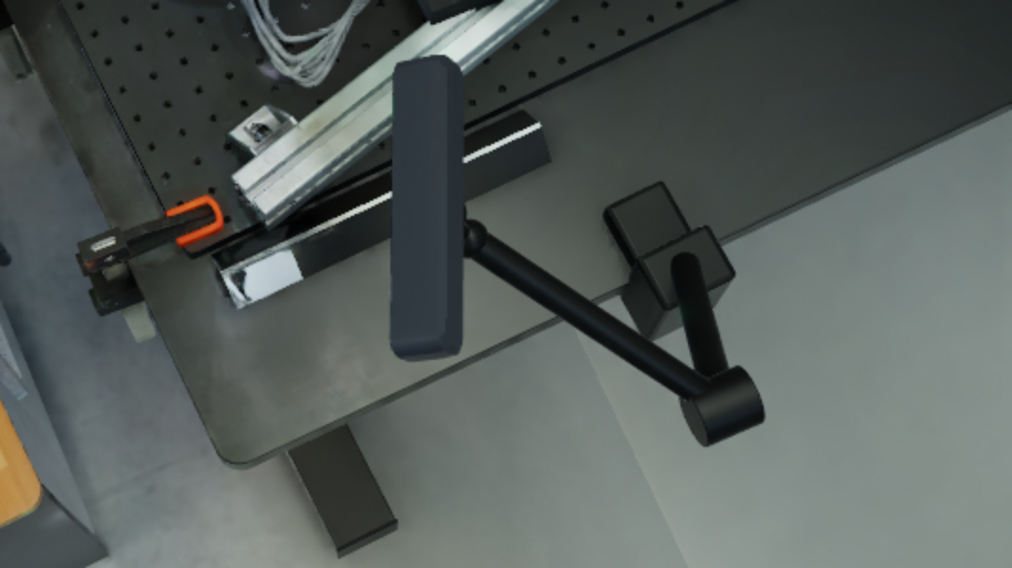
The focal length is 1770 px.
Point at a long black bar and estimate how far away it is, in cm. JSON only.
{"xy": [366, 209], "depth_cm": 129.2}
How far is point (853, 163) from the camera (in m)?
1.330
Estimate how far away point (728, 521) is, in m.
1.986
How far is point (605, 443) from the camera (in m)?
2.004
